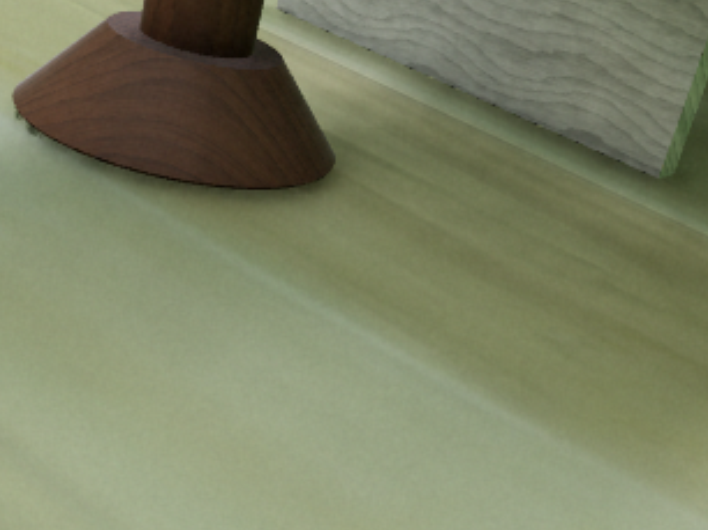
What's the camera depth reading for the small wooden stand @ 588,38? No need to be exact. 37 centimeters
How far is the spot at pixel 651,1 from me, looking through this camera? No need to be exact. 35 centimeters
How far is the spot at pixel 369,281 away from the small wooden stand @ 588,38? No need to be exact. 16 centimeters
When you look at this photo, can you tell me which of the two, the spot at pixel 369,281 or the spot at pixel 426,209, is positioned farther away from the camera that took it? the spot at pixel 426,209
